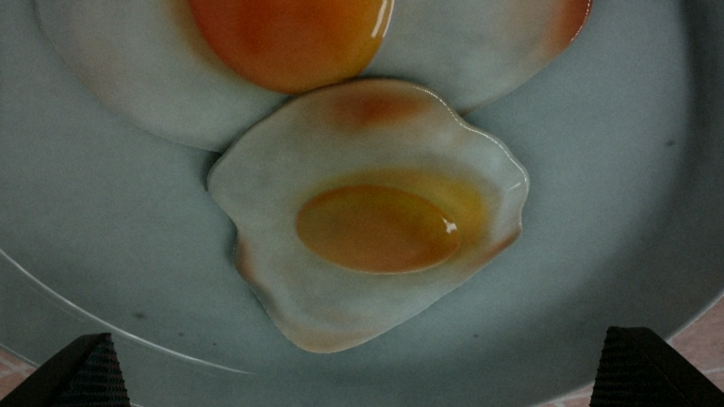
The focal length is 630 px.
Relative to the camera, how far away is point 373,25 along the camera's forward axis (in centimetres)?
10.5

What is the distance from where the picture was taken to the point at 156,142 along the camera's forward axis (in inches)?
5.24

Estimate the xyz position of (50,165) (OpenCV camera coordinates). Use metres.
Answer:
(-0.068, -0.008, 0.138)

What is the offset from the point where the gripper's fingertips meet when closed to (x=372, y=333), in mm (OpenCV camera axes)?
(3, 4, 61)

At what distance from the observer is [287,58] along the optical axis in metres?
0.11

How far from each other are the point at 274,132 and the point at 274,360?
96mm

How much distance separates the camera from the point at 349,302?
164 millimetres

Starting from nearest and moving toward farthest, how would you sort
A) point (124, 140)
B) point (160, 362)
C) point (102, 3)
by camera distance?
point (102, 3), point (124, 140), point (160, 362)

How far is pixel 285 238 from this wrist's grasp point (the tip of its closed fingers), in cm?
4.3

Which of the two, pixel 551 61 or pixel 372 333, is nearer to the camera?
pixel 551 61

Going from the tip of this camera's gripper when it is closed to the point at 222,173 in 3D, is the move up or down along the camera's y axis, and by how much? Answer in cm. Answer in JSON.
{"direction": "up", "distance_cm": 3.8}

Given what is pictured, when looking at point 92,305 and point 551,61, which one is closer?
point 551,61

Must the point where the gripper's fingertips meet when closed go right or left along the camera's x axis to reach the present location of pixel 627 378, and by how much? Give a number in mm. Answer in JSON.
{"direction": "right", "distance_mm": 44}

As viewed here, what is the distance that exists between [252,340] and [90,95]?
9.1 cm

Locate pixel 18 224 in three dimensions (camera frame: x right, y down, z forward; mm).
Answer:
(-82, 5, 151)

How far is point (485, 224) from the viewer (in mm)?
139

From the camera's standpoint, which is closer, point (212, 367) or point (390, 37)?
point (390, 37)

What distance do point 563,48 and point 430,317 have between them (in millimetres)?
90

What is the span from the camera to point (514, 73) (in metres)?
0.12

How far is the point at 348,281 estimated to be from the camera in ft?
0.52

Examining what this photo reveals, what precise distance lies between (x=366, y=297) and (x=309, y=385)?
0.05 metres

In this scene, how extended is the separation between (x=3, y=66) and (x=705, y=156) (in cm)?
14.2

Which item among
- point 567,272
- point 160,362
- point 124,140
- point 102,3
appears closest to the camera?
point 102,3

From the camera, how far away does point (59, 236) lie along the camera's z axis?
155 mm

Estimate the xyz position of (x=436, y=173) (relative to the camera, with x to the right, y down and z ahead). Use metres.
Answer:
(0.015, -0.006, 0.125)

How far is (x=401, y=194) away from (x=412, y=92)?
0.03 meters

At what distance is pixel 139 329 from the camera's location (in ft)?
0.59
